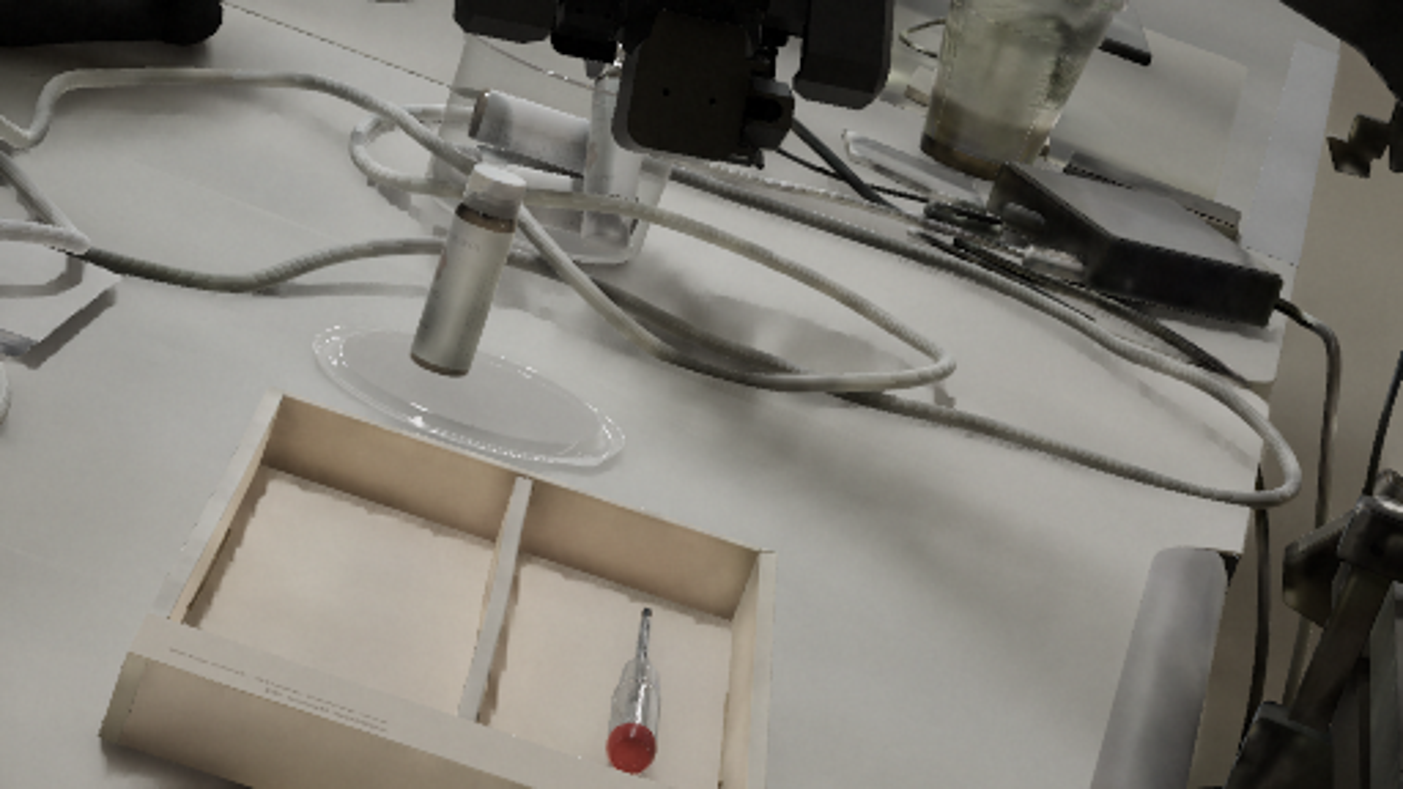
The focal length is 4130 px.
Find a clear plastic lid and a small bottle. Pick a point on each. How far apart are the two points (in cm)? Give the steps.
Clear plastic lid: pixel (530, 417), depth ≈ 153.1 cm
Small bottle: pixel (469, 272), depth ≈ 153.0 cm
Difference in the image plane ≈ 5.8 cm
Depth difference = 153.1 - 153.0 = 0.1 cm
Straight-line distance = √(difference in the image plane² + depth difference²) = √(5.8² + 0.1²) = 5.8 cm
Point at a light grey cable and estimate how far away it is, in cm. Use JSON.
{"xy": [656, 316], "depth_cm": 172.1}
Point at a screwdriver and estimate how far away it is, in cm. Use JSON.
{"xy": [637, 749], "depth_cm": 121.8}
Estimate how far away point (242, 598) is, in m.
1.262
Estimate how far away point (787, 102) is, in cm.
170.3
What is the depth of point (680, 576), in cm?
139.4
